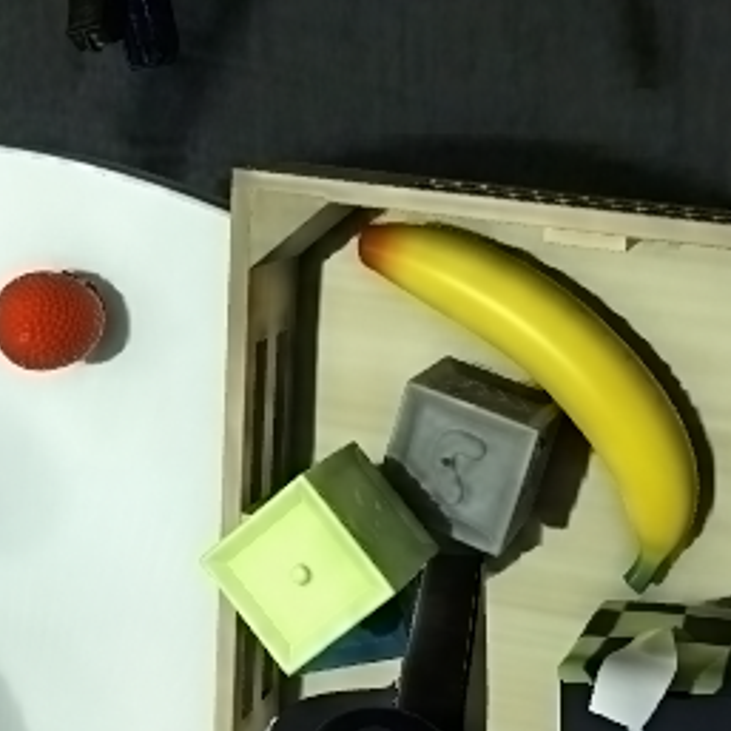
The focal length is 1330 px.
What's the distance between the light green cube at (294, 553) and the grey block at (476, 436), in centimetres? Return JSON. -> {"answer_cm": 8.2}
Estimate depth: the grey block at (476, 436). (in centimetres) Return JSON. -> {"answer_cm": 50.0}
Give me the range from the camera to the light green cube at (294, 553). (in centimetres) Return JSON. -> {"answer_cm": 47.4}
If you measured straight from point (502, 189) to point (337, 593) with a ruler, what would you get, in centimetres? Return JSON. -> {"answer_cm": 16.9}
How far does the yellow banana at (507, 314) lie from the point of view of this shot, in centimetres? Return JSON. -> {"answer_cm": 50.2}
